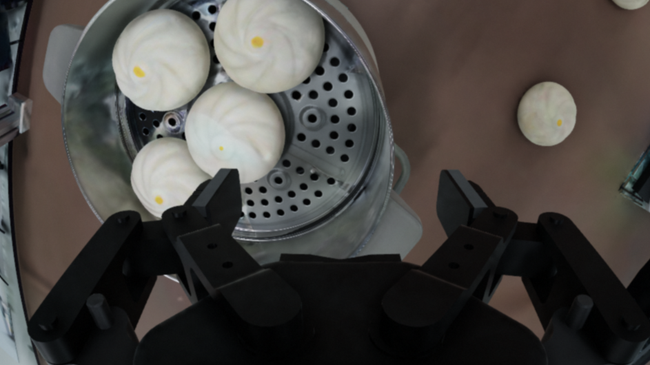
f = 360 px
Query: Figure out whether the white bun at 163,72 lies left or right of the hand. Answer in JSON.
Result: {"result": "left"}
Query: which way to nudge the arm for the point at 486,3, left or right
Answer in JSON.
Result: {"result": "right"}
Query: Which one is the hand closer to, the point at 328,150 or the point at 422,5? Answer in JSON.
Result: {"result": "point at 328,150"}
Query: How much up-down offset separates the white bun at 163,72 from the TCP's approach line in the tool frame (centimeters)? Answer in JSON. Use signs: + is up.
Result: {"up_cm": 4.2}
Query: Determine the axial distance between the fingertips and the white bun at 163,72. [centimeters] Answer in JSON.
Result: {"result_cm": 8.9}
Query: Forward distance along the gripper's axis, fingertips to the point at 486,3 (centimeters)? Answer in JSON.
Result: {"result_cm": 25.3}
